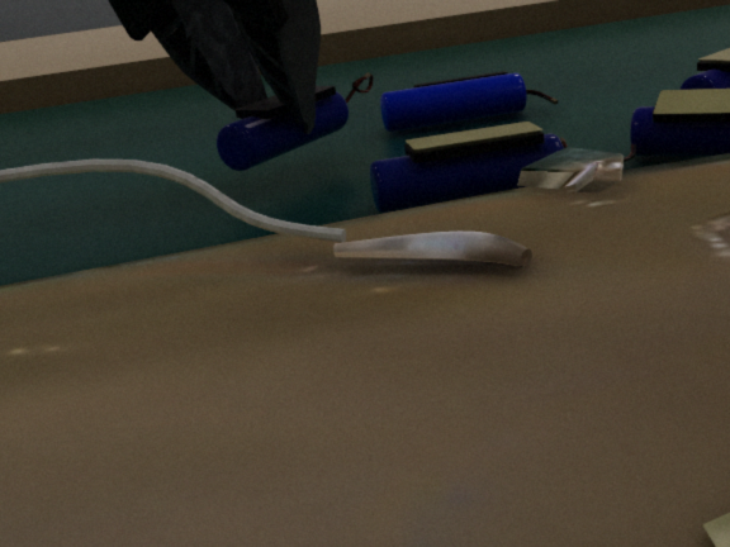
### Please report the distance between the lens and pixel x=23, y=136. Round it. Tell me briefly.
57 cm from the camera.

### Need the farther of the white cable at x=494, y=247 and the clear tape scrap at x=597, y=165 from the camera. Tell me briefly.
The farther one is the clear tape scrap.

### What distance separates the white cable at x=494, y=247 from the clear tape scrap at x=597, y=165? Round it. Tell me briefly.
Just about 7 cm.

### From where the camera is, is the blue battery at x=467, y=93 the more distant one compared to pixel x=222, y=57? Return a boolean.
true

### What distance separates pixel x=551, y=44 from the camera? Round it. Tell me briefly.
Roughly 66 cm.

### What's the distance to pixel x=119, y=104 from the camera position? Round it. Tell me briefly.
Depth: 64 cm.

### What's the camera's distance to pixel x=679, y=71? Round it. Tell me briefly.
Roughly 53 cm from the viewpoint.

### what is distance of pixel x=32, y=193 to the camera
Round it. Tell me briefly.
About 44 cm from the camera.

